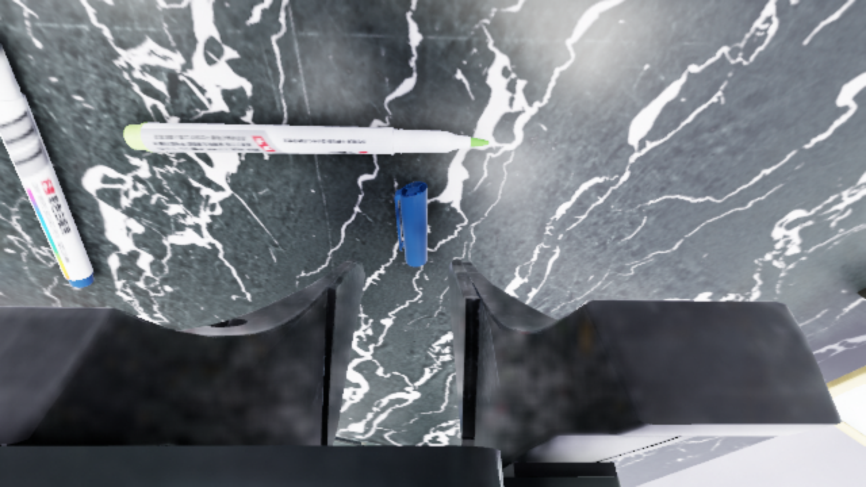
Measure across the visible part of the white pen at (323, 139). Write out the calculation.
True size ≈ 13.5 cm
Edge pixels: (124, 137), (489, 141)
Apparent size = √((489 - 124)² + (141 - 137)²) = 365 px
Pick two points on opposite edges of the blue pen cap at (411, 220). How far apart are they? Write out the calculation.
True size ≈ 4.1 cm
Edge pixels: (411, 182), (411, 266)
Apparent size = 266 - 182 = 84 px
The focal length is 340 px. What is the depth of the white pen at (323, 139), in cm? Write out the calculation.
Distance from the camera = focal length · true size / apparent size = 340 · 13.5 / 365 = 12.6 cm
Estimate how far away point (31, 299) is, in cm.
19.6
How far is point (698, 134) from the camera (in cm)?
13.4
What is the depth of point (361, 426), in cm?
30.3
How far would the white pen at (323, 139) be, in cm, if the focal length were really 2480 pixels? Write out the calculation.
Distance from the camera = focal length · true size / apparent size = 2480 · 13.5 / 365 = 91.7 cm
